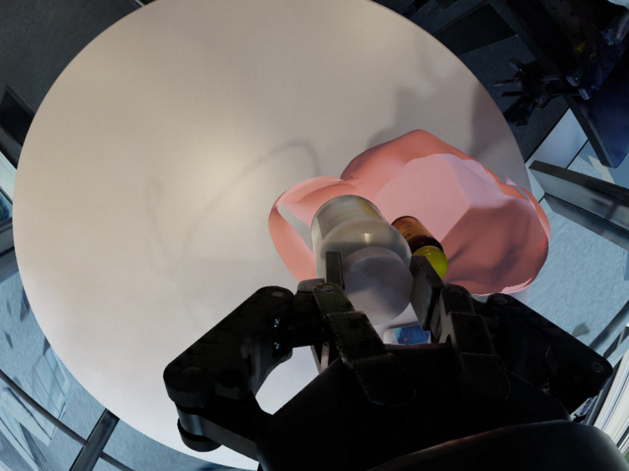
Q1. Please tell me the depth of the spot at x=338, y=76 as seen from the camera. No need to be exact.
A1. 36 cm

Q2. Say the depth of the spot at x=85, y=10. No need to be exact.
A2. 115 cm

Q3. Estimate how far the spot at x=439, y=16 lies from the spot at x=617, y=322 in the physical scene. No need to be exact.
A3. 137 cm

Q4. Depth reading at the spot at x=617, y=322? No need to be exact.
A4. 66 cm

